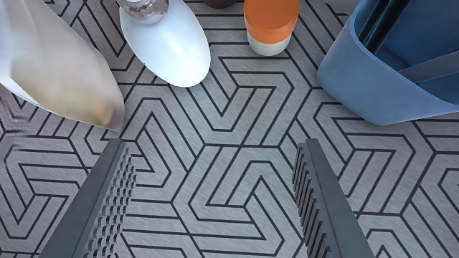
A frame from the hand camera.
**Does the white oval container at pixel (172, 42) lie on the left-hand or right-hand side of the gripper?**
I'd say left.

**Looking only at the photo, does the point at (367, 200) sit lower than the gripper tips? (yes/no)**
Yes.

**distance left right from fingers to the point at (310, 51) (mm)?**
Roughly 74 mm right.

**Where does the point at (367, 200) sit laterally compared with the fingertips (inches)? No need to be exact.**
5 in right, more or less.

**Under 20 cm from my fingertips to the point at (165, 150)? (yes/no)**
yes

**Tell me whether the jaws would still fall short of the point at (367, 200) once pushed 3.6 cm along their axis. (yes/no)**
yes

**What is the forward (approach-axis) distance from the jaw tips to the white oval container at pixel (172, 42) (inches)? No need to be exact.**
Around 4 in forward.

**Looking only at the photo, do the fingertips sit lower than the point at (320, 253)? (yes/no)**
No.

